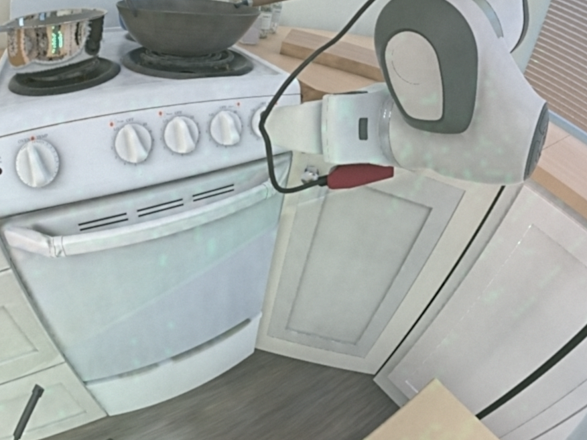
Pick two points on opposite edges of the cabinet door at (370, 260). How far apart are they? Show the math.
Actual size ≈ 32.7 cm
Opposite edges: (288, 240), (418, 272)
Size in pixels = √((418 − 288)² + (272 − 240)²) = 134 px
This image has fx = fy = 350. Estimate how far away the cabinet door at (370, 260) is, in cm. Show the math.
Depth = focal length × actual size / size in pixels = 350 × 32.7 / 134 = 85.4 cm
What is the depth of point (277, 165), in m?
0.60
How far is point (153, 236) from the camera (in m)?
0.43
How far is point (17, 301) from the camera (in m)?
0.37
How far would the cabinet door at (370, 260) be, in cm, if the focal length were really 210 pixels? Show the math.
Depth = focal length × actual size / size in pixels = 210 × 32.7 / 134 = 51.2 cm
